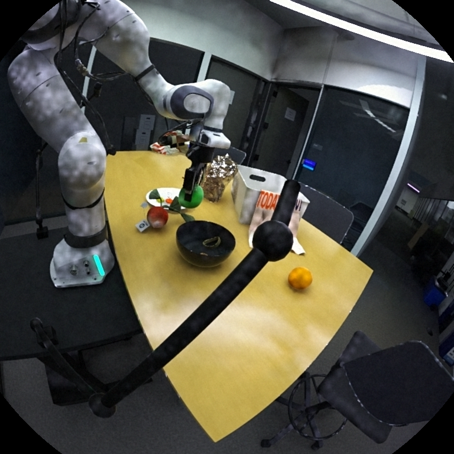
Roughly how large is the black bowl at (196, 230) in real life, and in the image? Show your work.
Physical size ≈ 16.6 cm
Edge pixels: (176, 243), (235, 243)
Apparent size = 235 - 176 = 59 px
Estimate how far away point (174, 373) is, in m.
0.264
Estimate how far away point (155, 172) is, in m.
1.103
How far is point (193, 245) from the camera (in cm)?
58.9
